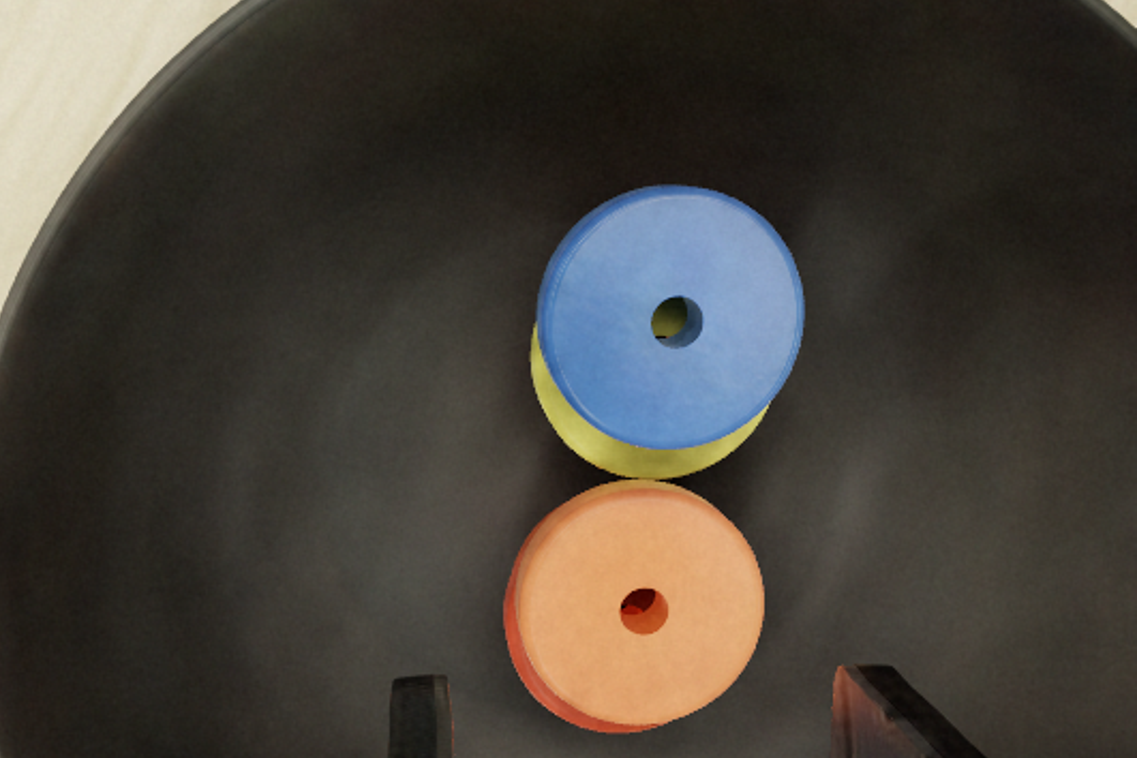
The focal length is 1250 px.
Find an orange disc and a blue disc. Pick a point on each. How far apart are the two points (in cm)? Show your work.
Orange disc: at (574, 600), depth ~ 18.7 cm
Blue disc: at (664, 240), depth ~ 17.3 cm
Difference in the image plane ~ 5.2 cm
Depth difference = 18.7 - 17.3 = 1.4 cm
Total distance = sqrt(difference in the image plane**2 + depth difference**2) = sqrt(5.2**2 + 1.4**2) = 5.4 cm
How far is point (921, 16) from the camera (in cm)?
15.9
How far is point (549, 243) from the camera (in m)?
0.205
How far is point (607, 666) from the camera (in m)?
0.189
